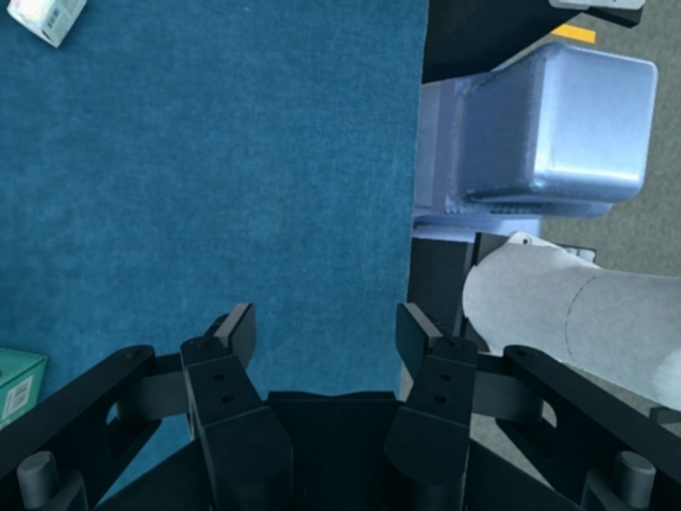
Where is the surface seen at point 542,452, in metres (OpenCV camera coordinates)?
(0.052, 0.051, 0.087)

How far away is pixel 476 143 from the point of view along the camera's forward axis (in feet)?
1.85

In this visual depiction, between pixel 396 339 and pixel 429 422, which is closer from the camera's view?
pixel 429 422

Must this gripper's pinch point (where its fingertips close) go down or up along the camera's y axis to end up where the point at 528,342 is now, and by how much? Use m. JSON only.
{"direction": "down", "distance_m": 0.072}

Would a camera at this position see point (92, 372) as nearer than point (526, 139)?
Yes

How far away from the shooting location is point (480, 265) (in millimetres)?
460

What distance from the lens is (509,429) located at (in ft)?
0.32

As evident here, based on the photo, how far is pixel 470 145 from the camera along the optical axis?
22.76 inches

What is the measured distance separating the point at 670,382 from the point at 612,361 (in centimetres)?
3.9

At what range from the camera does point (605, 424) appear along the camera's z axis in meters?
0.07

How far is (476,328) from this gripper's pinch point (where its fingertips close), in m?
0.39

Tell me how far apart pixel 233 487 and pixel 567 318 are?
0.38m

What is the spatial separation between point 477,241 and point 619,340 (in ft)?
0.67

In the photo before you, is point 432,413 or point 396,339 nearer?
point 432,413

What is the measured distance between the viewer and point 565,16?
51.5cm

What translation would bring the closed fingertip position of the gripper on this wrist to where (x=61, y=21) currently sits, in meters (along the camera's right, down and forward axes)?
(-0.272, -0.264, 0.156)

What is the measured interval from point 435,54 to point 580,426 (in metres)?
0.72

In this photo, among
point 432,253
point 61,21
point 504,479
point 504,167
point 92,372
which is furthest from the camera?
point 432,253

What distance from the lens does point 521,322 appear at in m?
0.39

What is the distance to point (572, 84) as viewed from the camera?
45.2 cm

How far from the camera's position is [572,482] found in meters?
0.08

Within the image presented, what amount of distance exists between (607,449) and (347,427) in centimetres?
5.2

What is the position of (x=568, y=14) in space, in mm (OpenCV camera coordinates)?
(342, -363, 510)

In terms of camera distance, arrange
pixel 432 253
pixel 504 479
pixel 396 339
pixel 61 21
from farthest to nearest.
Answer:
1. pixel 432 253
2. pixel 61 21
3. pixel 396 339
4. pixel 504 479

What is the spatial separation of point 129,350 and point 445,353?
9.2cm

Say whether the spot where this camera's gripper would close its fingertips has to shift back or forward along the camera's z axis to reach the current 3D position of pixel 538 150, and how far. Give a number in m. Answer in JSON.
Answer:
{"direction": "forward", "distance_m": 0.312}

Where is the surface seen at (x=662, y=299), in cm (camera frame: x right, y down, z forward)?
(25.8, 3.6, 27.8)
